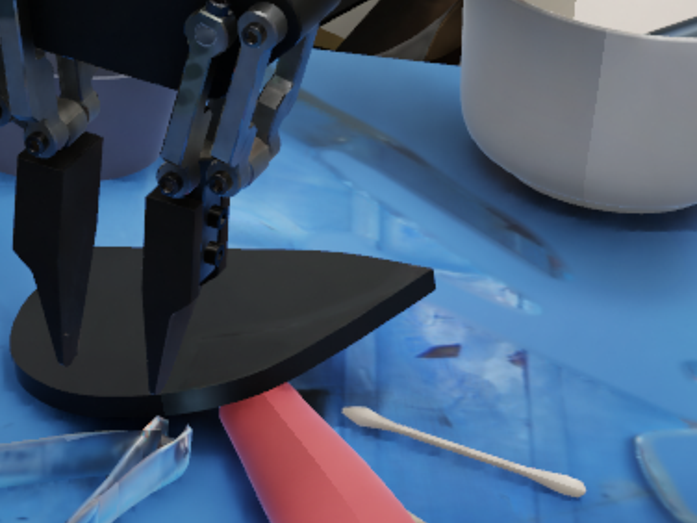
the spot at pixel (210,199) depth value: 36.4 inches.
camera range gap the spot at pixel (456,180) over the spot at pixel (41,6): 11.8 inches.
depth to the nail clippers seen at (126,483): 39.0 inches.
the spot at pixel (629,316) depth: 44.7 inches.
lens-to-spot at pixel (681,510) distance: 40.6 inches.
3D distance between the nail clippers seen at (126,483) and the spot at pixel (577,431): 5.5 inches.
